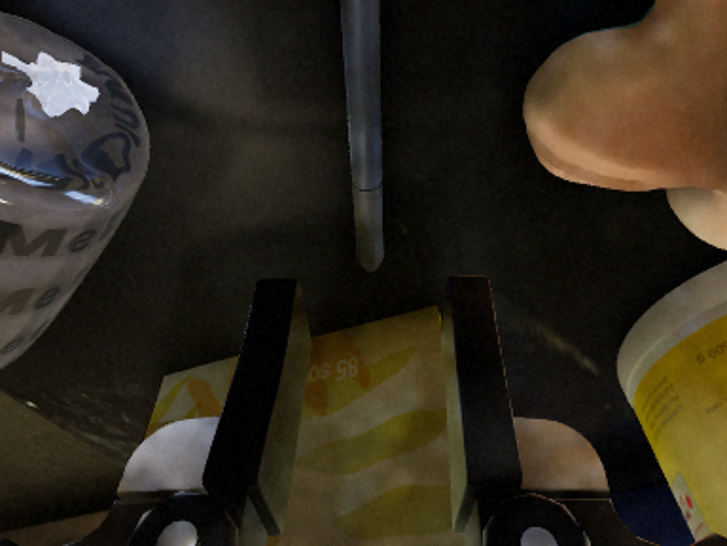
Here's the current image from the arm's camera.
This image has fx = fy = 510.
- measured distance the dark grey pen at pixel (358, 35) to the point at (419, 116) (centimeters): 3.0
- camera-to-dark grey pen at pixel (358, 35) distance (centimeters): 10.9
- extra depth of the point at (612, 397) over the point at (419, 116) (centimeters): 11.4
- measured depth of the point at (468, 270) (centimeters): 17.6
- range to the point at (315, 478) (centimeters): 15.6
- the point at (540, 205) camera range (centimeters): 15.7
